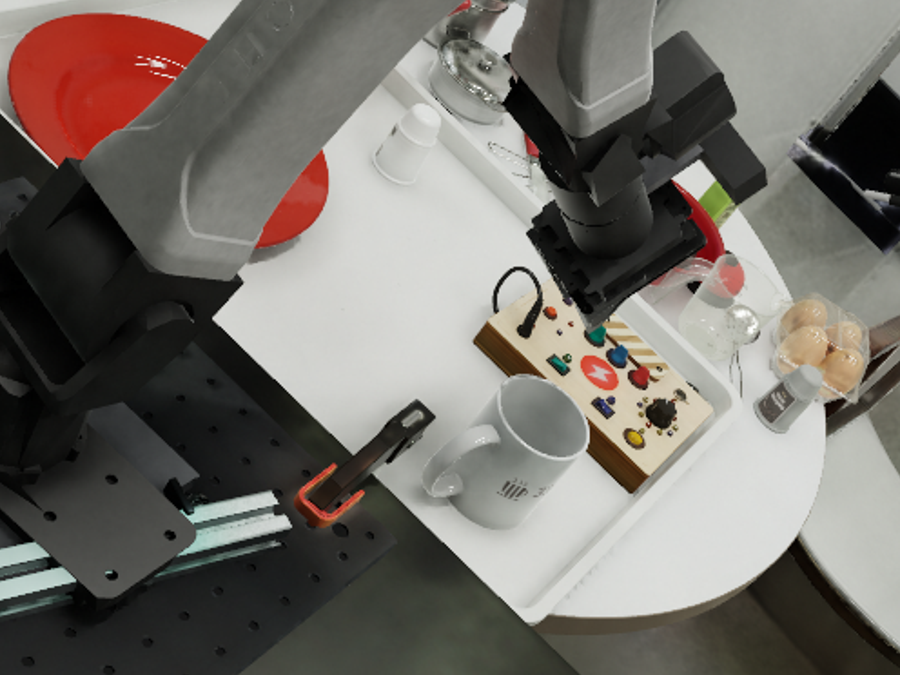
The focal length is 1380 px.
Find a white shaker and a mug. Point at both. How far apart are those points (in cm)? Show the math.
White shaker: at (420, 136), depth ~ 124.5 cm
Mug: at (521, 449), depth ~ 101.2 cm
Difference in the image plane ~ 30.7 cm
Depth difference = 124.5 - 101.2 = 23.3 cm
Distance = sqrt(difference in the image plane**2 + depth difference**2) = sqrt(30.7**2 + 23.3**2) = 38.5 cm
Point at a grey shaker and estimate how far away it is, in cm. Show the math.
Pixel: (806, 378)
Edges: (763, 424), (817, 370)
Size in pixels = sqrt((817 - 763)**2 + (424 - 370)**2) = 76 px
Physical size ~ 7.7 cm
Distance = focal length * physical size / size in pixels = 1380 * 7.7 / 76 = 139.8 cm
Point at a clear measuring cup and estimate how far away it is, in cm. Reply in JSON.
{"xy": [715, 336], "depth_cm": 137.6}
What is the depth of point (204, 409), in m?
0.775
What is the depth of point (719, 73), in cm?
81.9
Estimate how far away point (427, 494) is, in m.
1.061
